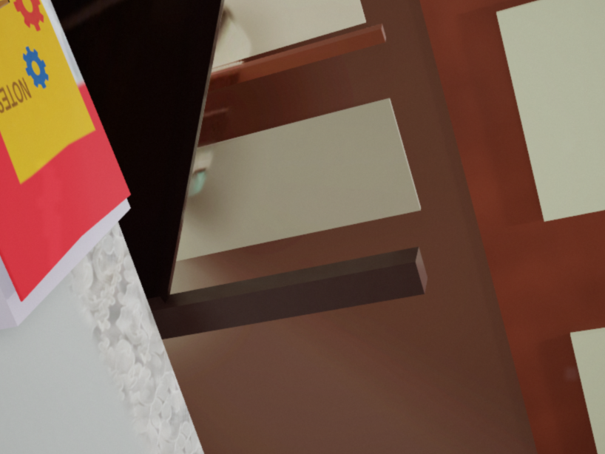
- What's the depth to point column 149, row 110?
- 71.6 cm
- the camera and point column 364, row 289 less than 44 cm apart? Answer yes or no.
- no
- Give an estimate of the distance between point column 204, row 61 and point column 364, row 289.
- 22.8 cm
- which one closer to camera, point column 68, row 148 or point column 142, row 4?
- point column 68, row 148
